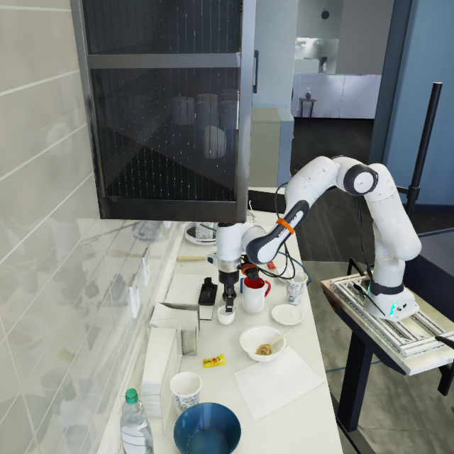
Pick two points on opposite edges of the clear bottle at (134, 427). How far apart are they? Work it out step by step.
Real span ~ 7.5 cm
Opposite edges: (120, 429), (150, 425)
Span in the image = sqrt((150 - 120)**2 + (429 - 425)**2) = 30 px
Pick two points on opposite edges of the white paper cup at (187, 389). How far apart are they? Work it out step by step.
Real span ~ 9.5 cm
Opposite edges: (182, 372), (192, 406)
Span in the image = sqrt((192 - 182)**2 + (406 - 372)**2) = 35 px
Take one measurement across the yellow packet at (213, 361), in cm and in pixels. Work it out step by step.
Real span ~ 7.4 cm
Opposite edges: (202, 365), (224, 358)
Span in the image = sqrt((224 - 202)**2 + (365 - 358)**2) = 23 px
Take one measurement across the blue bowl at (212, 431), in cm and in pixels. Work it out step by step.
Real span ~ 17.5 cm
Opposite edges: (173, 428), (241, 428)
Span in the image = 241 - 173 = 68 px
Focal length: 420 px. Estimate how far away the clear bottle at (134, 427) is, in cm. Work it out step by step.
Distance = focal length * real span / span in the image = 420 * 7.5 / 30 = 105.0 cm
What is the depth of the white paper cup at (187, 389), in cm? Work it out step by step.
Distance = focal length * real span / span in the image = 420 * 9.5 / 35 = 114.0 cm
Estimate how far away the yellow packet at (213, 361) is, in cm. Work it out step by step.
Distance = focal length * real span / span in the image = 420 * 7.4 / 23 = 135.1 cm
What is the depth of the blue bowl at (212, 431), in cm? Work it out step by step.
Distance = focal length * real span / span in the image = 420 * 17.5 / 68 = 108.1 cm
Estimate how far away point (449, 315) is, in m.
1.702
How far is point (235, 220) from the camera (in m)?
0.934
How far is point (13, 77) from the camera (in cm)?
57.9
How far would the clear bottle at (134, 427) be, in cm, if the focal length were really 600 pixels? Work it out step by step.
Distance = focal length * real span / span in the image = 600 * 7.5 / 30 = 150.0 cm
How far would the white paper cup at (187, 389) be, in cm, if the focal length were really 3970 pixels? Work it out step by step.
Distance = focal length * real span / span in the image = 3970 * 9.5 / 35 = 1077.6 cm
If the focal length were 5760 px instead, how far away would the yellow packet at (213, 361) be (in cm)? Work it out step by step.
Distance = focal length * real span / span in the image = 5760 * 7.4 / 23 = 1853.2 cm
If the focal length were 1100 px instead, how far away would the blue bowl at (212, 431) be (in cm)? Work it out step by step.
Distance = focal length * real span / span in the image = 1100 * 17.5 / 68 = 283.1 cm
